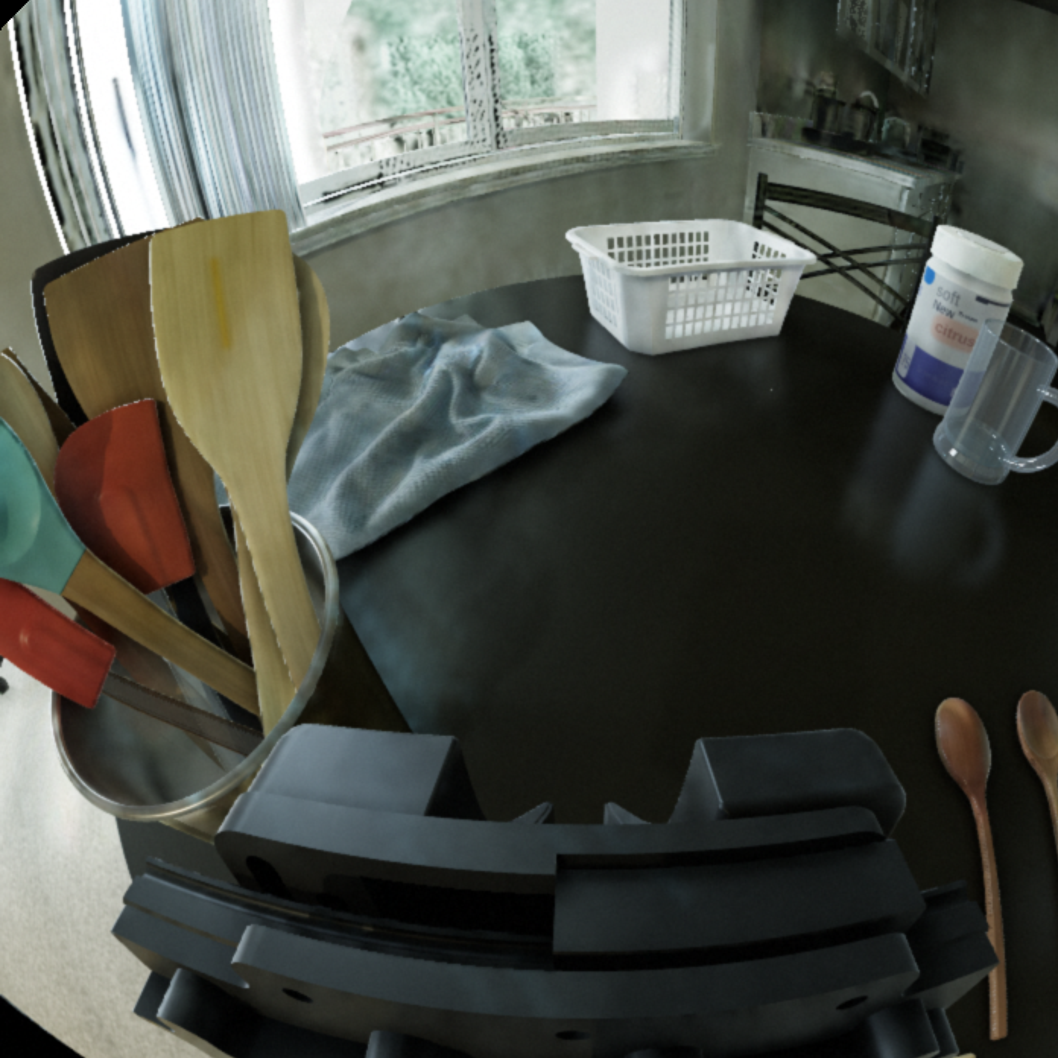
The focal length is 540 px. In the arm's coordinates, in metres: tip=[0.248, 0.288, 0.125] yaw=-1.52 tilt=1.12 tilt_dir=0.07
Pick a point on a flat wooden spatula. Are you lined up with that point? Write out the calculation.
Flat wooden spatula: at (224, 377)
Spot straight below the gripper: (585, 872)
Offset right in the picture ≈ -0.132 m
Offset up in the picture ≈ 0.115 m
Picture right, in the arm's axes = (cos(yaw), sin(yaw)) = (cos(-1.52), sin(-1.52)) = (0.051, -0.999)
Picture up, in the arm's axes = (-sin(yaw), cos(yaw)) = (0.999, 0.051)
Move = offset right × picture right + offset up × picture up = -0.132 × (0.051, -0.999) + 0.115 × (0.999, 0.051) = (0.108, 0.138) m
Target = tip + move = (0.248, 0.288) + (0.108, 0.138) = (0.356, 0.426) m
Length of the move = √(0.108² + 0.138²) = 0.175 m
Lined up (within 0.02 m)? 0.175 ≥ 0.02, so no
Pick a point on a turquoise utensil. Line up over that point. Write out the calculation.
Turquoise utensil: at (35, 551)
Spot straight below the gripper: (585, 872)
Offset right in the picture ≈ -0.208 m
Offset up in the picture ≈ 0.046 m
Picture right, in the arm's axes = (cos(yaw), sin(yaw)) = (cos(-1.52), sin(-1.52)) = (0.051, -0.999)
Picture up, in the arm's axes = (-sin(yaw), cos(yaw)) = (0.999, 0.051)
Move = offset right × picture right + offset up × picture up = -0.208 × (0.051, -0.999) + 0.046 × (0.999, 0.051) = (0.035, 0.210) m
Target = tip + move = (0.248, 0.288) + (0.035, 0.210) = (0.283, 0.498) m
Length of the move = √(0.035² + 0.210²) = 0.213 m
Already lined up (within 0.02 m)? 0.213 ≥ 0.02, so no
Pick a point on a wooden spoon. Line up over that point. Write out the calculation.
Wooden spoon: at (958, 756)
Spot straight below the gripper: (585, 872)
Offset right in the picture ≈ 0.232 m
Offset up in the picture ≈ 0.042 m
Picture right, in the arm's axes = (cos(yaw), sin(yaw)) = (cos(-1.52), sin(-1.52)) = (0.051, -0.999)
Picture up, in the arm's axes = (-sin(yaw), cos(yaw)) = (0.999, 0.051)
Move = offset right × picture right + offset up × picture up = 0.232 × (0.051, -0.999) + 0.042 × (0.999, 0.051) = (0.054, -0.230) m
Target = tip + move = (0.248, 0.288) + (0.054, -0.230) = (0.302, 0.058) m
Length of the move = √(0.054² + (-0.230)²) = 0.236 m
Already lined up (within 0.02 m)? 0.236 ≥ 0.02, so no
